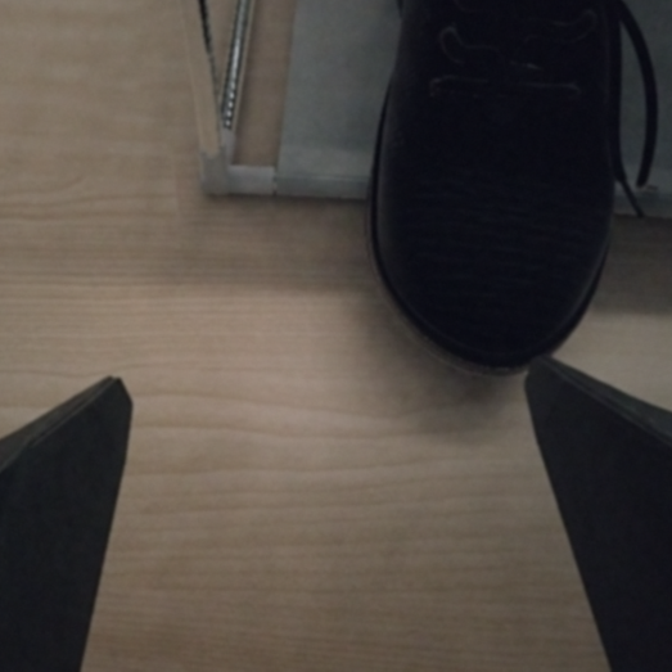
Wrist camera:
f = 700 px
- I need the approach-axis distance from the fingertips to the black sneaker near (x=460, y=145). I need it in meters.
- about 0.117 m
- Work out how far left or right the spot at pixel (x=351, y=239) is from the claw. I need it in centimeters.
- right by 1.8 cm
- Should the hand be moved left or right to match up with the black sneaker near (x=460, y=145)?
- right
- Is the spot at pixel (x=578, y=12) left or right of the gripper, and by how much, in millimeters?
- right by 96 mm
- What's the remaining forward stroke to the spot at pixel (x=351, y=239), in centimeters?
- about 14.3 cm
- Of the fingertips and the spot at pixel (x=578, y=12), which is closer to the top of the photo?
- the spot at pixel (x=578, y=12)
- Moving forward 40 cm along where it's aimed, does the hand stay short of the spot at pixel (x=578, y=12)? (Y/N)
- N
